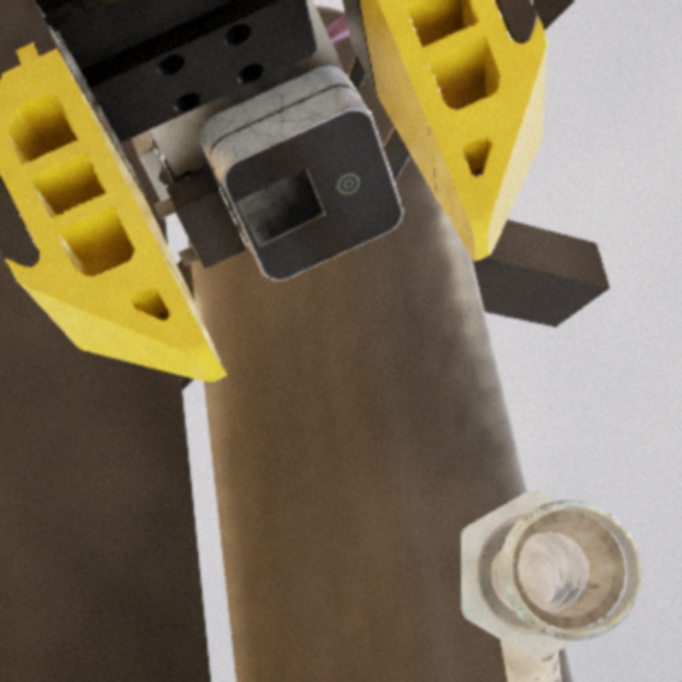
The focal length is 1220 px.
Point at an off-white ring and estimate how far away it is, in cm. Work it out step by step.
Position in the image: (610, 622)
Endpoints: (500, 570), (642, 570)
Size in the image = 642 - 500 = 142 px
Physical size: about 1.8 cm
Distance from the camera = focal length * physical size / size in the image = 1220 * 1.8 / 142 = 15.5 cm
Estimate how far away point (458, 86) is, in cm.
22.8
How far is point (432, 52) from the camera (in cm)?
21.7
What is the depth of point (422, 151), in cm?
23.7
